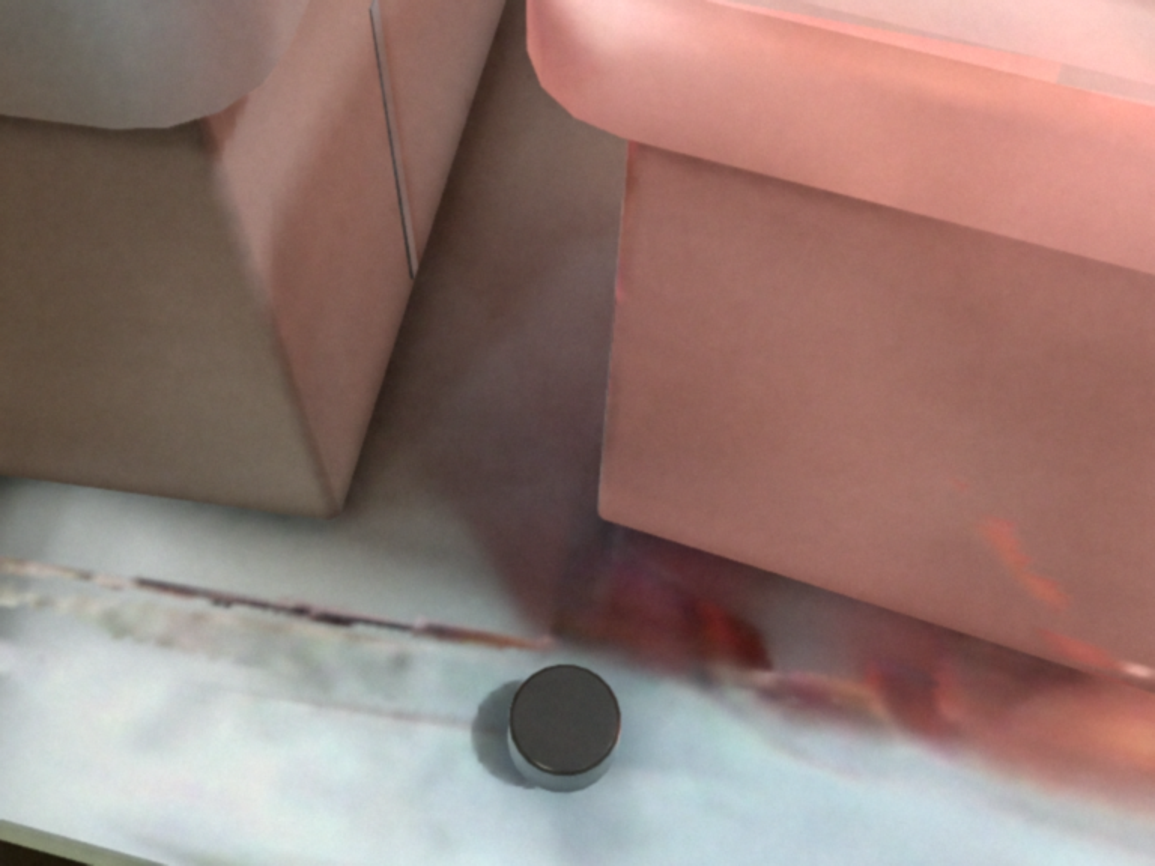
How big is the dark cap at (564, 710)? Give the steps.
Real size ≈ 1.9 cm
Edge pixels: (564, 664), (564, 792)
Size in the image = 792 - 664 = 128 px
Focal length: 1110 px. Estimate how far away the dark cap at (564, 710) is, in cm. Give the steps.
Depth = focal length × real size / size in the image = 1110 × 1.9 / 128 = 16.5 cm
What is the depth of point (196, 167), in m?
0.115
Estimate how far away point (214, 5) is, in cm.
9.0
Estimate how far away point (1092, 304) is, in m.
0.111
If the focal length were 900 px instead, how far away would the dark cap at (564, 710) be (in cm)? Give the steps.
Depth = focal length × real size / size in the image = 900 × 1.9 / 128 = 13.4 cm
